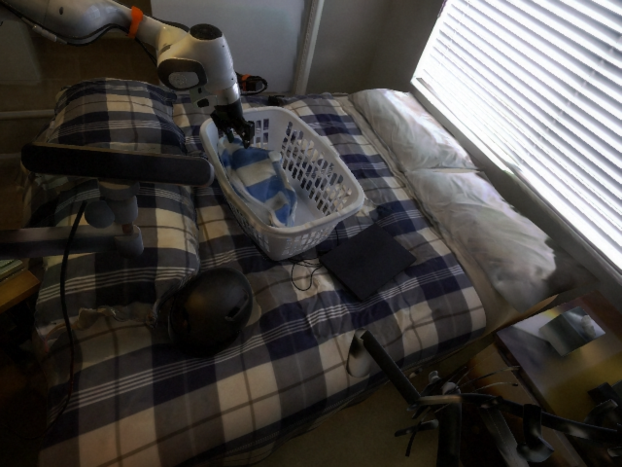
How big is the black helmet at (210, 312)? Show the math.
Physical span ≈ 26.9 cm
Edges: (175, 346), (246, 278)
Apparent span = √((246 - 175)² + (346 - 278)²) = 98 px
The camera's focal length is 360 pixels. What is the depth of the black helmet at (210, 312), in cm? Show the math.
Distance from the camera = focal length × physical span / apparent span = 360 × 26.9 / 98 = 98.8 cm
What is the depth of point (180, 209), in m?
1.129
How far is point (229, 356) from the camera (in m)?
1.043
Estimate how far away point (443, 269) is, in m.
1.392
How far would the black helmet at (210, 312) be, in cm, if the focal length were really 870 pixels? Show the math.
Distance from the camera = focal length × physical span / apparent span = 870 × 26.9 / 98 = 238.8 cm
